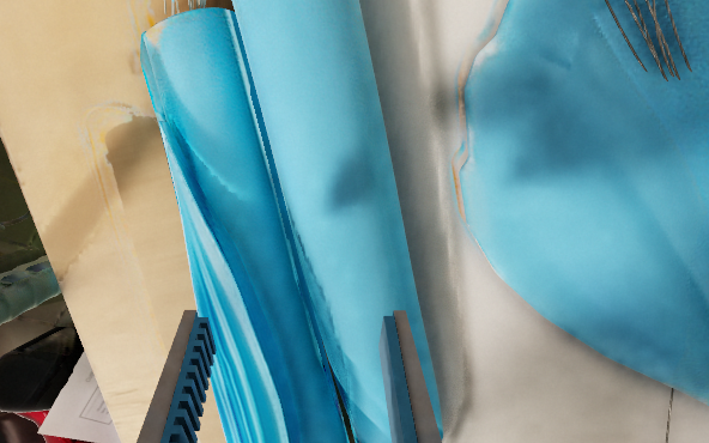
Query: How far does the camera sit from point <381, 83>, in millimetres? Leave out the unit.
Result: 186
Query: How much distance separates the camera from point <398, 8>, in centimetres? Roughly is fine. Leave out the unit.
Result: 18
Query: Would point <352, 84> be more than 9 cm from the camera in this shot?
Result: yes
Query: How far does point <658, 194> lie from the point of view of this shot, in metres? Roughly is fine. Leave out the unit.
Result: 0.17
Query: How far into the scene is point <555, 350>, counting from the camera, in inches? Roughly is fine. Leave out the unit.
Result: 8
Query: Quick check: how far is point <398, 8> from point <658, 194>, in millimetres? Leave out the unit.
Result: 125
